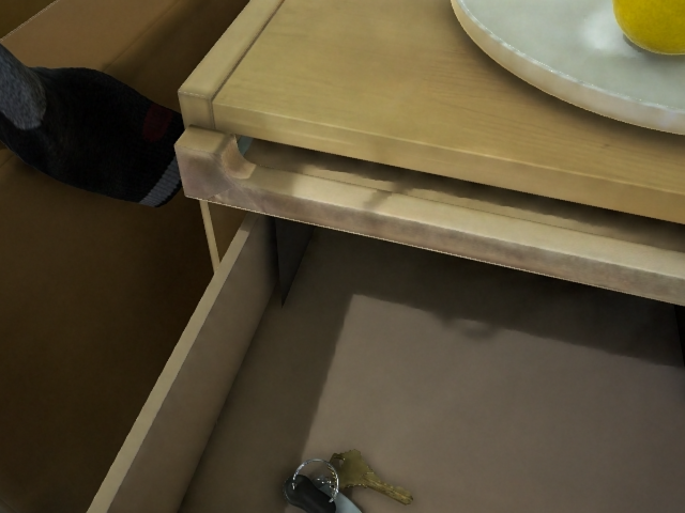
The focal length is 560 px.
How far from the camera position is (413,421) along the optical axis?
1.202 ft

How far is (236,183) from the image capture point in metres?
0.30

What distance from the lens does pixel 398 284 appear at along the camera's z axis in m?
0.44

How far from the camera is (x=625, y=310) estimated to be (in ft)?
1.42

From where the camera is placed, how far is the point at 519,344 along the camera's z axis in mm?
409

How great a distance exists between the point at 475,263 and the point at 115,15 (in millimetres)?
338

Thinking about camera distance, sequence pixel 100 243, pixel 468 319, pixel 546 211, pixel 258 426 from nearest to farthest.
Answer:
pixel 546 211, pixel 258 426, pixel 100 243, pixel 468 319

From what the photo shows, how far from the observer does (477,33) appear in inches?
12.51

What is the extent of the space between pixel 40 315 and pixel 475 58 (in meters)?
0.31

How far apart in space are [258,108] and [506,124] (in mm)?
128

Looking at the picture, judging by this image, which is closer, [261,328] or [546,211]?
[546,211]

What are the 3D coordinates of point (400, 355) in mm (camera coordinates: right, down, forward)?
(42, 71, 399)

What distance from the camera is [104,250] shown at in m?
0.40

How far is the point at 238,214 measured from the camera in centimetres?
43.0

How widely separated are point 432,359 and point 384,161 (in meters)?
0.17

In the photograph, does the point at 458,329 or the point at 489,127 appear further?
the point at 458,329

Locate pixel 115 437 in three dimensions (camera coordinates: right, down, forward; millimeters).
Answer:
(-198, 158, 486)

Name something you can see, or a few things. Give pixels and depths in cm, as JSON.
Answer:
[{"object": "dark grey sock", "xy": [102, 145], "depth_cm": 34.7}, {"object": "keys", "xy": [330, 498], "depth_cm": 32.3}]
